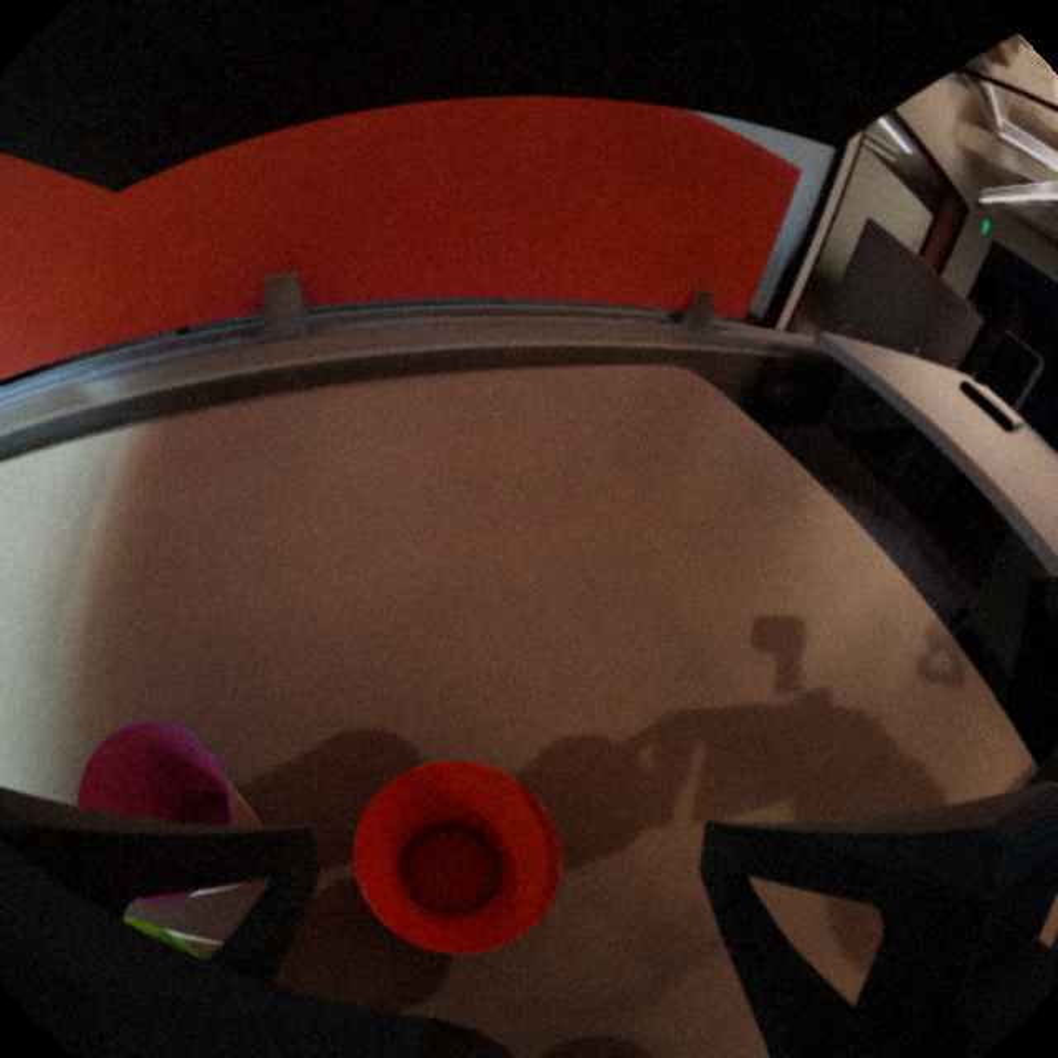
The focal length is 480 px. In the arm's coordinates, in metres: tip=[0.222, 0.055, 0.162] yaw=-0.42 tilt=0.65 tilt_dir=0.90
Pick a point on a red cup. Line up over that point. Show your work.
Red cup: pixel (475, 850)
Going straight down, the gripper lands at: (462, 884)
Offset right in the picture ≈ 0.005 m
Offset up in the picture ≈ 0.020 m
Picture right, in the arm's axes = (cos(yaw), sin(yaw)) = (cos(-0.42), sin(-0.42)) = (0.913, -0.408)
Picture up, in the arm's axes = (-sin(yaw), cos(yaw)) = (0.408, 0.913)
Move = offset right × picture right + offset up × picture up = 0.005 × (0.913, -0.408) + 0.020 × (0.408, 0.913) = (0.013, 0.016) m
New position = tip + move = (0.222, 0.055) + (0.013, 0.016) = (0.235, 0.071) m
Distance to move = √(0.013² + 0.016²) = 0.021 m
Lined up before the move (within 0.02 m)? 0.021 ≥ 0.02, so no
